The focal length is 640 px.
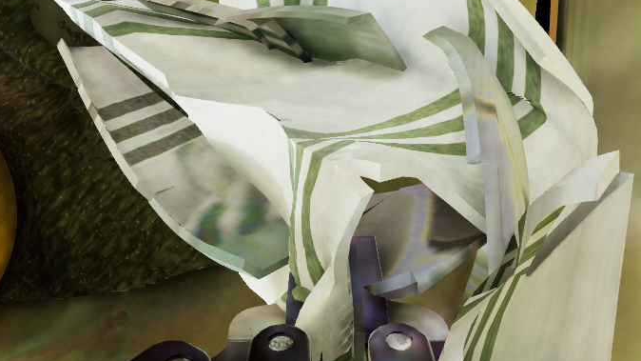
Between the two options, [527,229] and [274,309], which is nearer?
[527,229]

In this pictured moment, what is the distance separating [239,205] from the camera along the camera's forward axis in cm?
18.3

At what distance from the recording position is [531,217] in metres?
0.086

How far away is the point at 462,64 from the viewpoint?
5.62 inches

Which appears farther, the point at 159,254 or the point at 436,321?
the point at 159,254

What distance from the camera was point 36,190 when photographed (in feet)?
1.979

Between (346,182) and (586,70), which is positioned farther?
(586,70)

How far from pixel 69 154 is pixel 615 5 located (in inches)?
20.02

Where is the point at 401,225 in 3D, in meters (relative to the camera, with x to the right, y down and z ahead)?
(0.021, 0.012, 0.165)

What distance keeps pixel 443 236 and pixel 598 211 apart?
0.051m

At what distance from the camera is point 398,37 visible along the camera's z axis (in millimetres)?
192

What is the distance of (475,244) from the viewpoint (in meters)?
0.145

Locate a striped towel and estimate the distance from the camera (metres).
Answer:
(247, 77), 0.191 metres

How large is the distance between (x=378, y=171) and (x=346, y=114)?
48mm

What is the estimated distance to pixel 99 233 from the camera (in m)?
0.594

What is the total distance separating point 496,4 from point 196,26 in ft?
0.357

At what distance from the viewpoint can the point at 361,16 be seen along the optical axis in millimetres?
168

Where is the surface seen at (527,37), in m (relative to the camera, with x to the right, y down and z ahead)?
(0.047, -0.033, 0.146)
